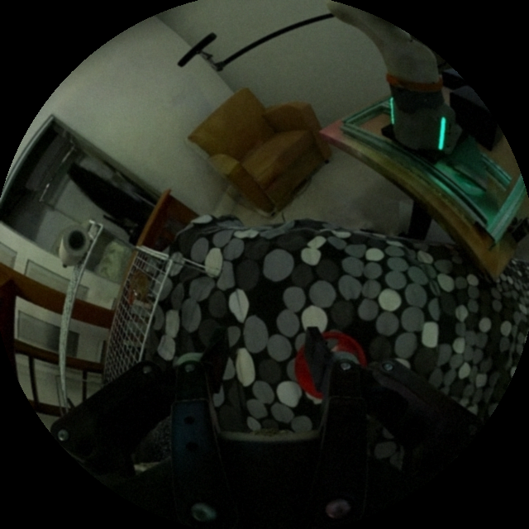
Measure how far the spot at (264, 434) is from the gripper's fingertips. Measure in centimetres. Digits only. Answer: 31.5
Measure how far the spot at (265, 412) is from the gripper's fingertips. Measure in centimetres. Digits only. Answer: 32.8
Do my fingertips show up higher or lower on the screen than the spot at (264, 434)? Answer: higher
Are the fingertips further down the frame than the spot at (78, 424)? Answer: no
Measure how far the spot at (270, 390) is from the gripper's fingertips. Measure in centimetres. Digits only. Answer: 28.9
